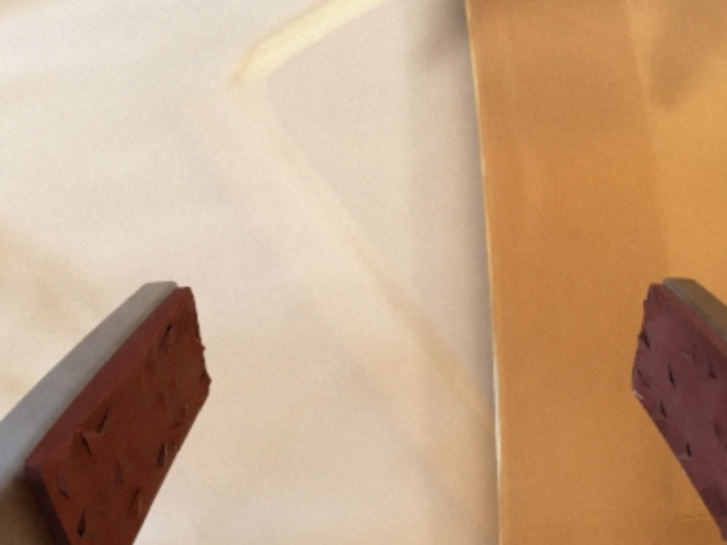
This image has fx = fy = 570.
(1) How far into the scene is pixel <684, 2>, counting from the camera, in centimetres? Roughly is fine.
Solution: 15 cm
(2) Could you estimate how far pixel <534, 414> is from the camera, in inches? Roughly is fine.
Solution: 5 in
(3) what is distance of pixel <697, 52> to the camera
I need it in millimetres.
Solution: 148 mm
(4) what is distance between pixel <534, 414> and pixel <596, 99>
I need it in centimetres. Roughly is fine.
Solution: 9 cm
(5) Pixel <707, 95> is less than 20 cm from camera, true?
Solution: yep
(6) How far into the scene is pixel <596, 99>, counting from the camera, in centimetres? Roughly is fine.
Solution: 15 cm
